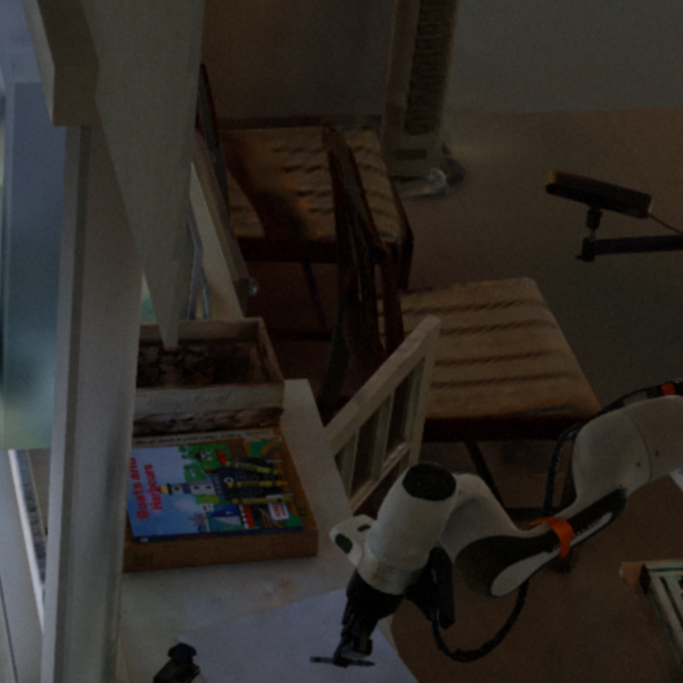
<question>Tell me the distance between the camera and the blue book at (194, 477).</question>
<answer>Estimated at 3.77 meters.</answer>
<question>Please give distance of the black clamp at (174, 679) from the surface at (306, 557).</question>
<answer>Straight line: 0.41 meters.</answer>
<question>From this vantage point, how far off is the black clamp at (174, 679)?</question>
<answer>About 3.40 meters.</answer>
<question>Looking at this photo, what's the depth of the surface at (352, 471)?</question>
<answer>It's 4.32 meters away.</answer>
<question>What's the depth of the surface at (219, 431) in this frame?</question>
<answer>Roughly 3.89 meters from the viewpoint.</answer>
